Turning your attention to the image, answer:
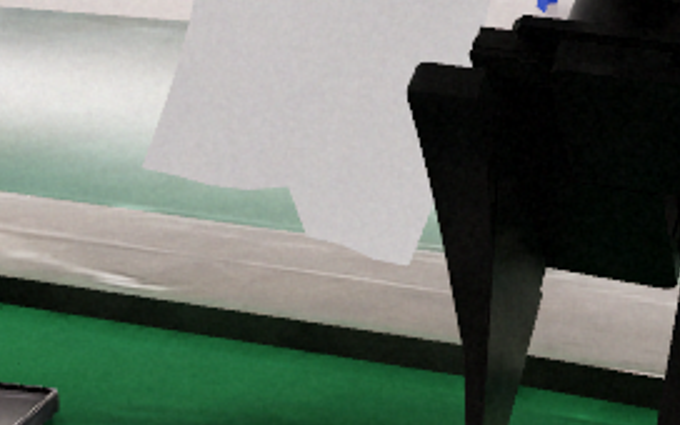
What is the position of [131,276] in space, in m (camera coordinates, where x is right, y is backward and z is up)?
(-0.090, -0.710, -0.027)

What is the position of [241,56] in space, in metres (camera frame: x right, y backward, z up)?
(-0.035, -0.588, 0.056)

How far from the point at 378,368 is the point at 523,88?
0.712 ft

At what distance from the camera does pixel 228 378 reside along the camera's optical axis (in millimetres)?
658

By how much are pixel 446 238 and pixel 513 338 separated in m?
0.043

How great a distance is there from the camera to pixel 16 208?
78.1cm

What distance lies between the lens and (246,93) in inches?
23.31

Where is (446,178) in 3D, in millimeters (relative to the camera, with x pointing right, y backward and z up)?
(28, -444, 9)

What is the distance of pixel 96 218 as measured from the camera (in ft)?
2.512

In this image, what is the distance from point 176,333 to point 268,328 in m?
0.043

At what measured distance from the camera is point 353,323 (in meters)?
0.662

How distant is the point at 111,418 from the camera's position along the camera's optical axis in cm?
63.8

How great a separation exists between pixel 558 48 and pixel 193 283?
309 millimetres

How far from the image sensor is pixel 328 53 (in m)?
0.587

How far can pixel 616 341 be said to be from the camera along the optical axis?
2.095 ft

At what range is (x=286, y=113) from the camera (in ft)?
1.949
